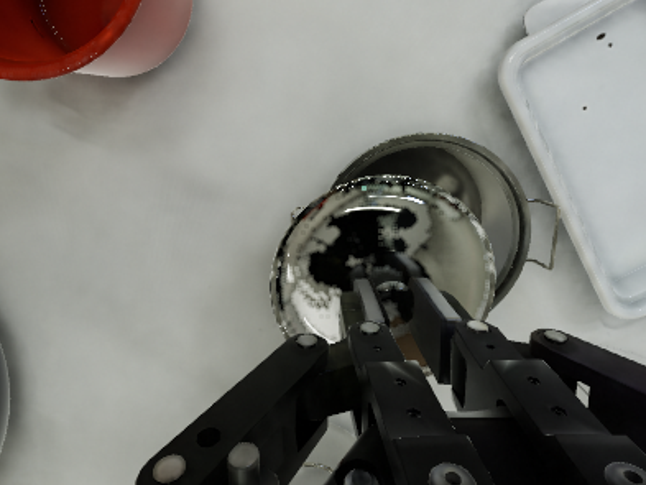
the white rectangular kitchenware at 633,64 along-axis offset from the jaw tips - 6.8 cm
L/R of the white rectangular kitchenware at 633,64 w.r.t. gripper - right
